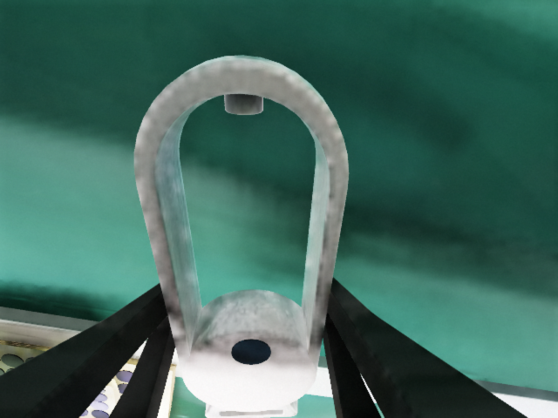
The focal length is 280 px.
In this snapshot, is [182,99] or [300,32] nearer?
[182,99]

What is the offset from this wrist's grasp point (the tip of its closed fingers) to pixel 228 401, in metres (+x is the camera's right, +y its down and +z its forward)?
(-0.010, 0.050, 0.007)

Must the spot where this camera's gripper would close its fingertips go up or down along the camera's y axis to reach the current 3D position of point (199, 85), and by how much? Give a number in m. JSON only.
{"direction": "up", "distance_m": 0.055}

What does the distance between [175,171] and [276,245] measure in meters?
0.103

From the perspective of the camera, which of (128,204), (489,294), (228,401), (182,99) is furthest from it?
(489,294)

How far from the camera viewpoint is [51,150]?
0.141 meters

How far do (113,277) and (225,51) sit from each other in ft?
0.511

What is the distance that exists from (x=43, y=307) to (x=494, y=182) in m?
0.303

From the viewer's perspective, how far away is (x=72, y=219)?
0.161m

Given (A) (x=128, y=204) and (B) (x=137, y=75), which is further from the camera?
(A) (x=128, y=204)

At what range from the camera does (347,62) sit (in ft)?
0.409

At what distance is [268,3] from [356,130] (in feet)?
0.221

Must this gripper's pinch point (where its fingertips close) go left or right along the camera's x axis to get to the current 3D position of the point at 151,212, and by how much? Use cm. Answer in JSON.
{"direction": "left", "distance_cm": 2.1}

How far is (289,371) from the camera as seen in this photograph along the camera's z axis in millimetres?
105

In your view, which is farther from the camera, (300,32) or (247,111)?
(300,32)

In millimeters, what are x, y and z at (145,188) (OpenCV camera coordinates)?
(-32, -5, 66)

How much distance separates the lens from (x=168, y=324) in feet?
0.308

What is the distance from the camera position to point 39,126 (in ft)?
0.445

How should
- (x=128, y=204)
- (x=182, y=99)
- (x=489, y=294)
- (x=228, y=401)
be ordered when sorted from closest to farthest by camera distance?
(x=182, y=99) < (x=228, y=401) < (x=128, y=204) < (x=489, y=294)

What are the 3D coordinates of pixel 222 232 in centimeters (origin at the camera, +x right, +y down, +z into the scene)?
(-3.4, 1.5, 16.7)

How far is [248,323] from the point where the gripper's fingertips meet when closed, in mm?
15

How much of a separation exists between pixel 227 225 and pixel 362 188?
0.267 feet

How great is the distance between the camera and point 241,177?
150 millimetres

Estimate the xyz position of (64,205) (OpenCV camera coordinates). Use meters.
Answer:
(-0.122, -0.002, 0.157)

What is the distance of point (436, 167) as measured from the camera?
149mm

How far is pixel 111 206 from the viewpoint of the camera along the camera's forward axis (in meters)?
0.157

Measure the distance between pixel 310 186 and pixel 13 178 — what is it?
0.528ft
